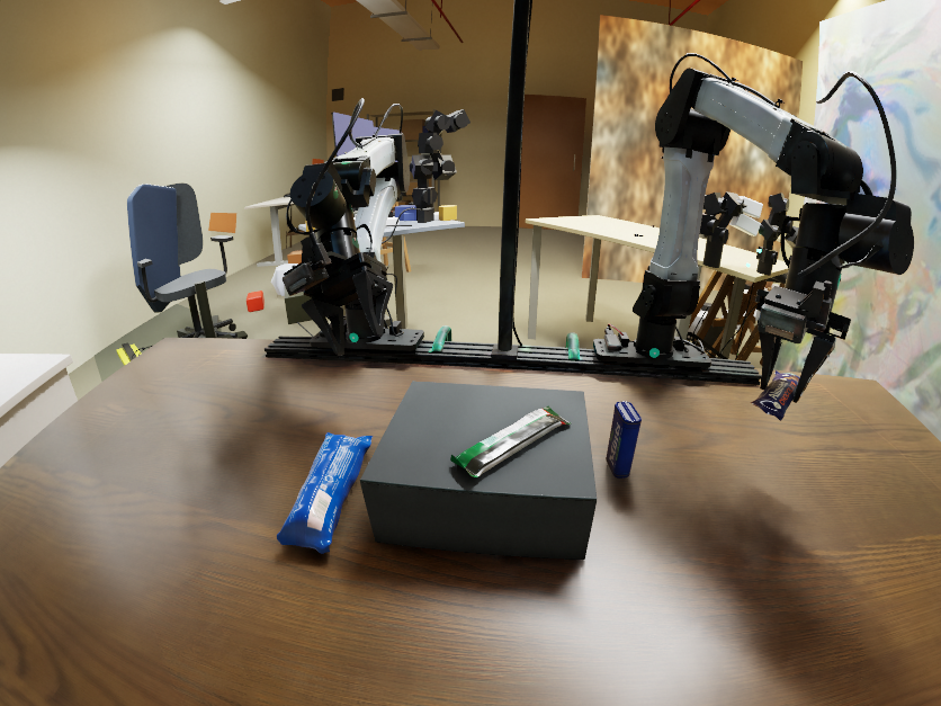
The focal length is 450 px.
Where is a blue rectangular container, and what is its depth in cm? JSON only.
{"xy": [625, 453], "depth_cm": 49.3}
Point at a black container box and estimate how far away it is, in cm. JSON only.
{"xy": [426, 429], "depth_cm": 43.8}
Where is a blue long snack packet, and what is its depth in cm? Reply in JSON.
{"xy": [334, 490], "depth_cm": 41.9}
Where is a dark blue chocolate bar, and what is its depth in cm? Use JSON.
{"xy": [781, 393], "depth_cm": 41.2}
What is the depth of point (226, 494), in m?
0.433
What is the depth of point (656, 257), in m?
0.652
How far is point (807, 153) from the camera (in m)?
0.343
